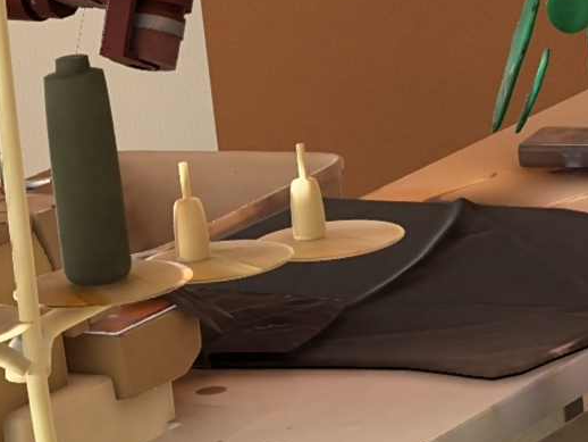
[request] Range to the surface at <560, 418> in meters? Round it.
[reply] 3.6 m
[request] What's the length of the vector from the surface at <312, 243> to the surface at <560, 418> in meters? Round it.
[reply] 0.7 m
[request] Which is closer: the surface at <514, 251>, the surface at <103, 178>?
[reply] The surface at <103, 178>
[request] Find the distance between the surface at <567, 14> and the camera. Use meters. Round it.
[reply] 3.8 m
[request] What distance separates the surface at <312, 243> from the camera in meters? Round it.
[reply] 2.9 m
[request] What is the true 3D distance from the surface at <103, 178> to the surface at <547, 139> in meters? Round it.
[reply] 1.3 m
[request] Are the camera and the surface at <547, 139> separated by more than 6.5 m? True or false?
[reply] False
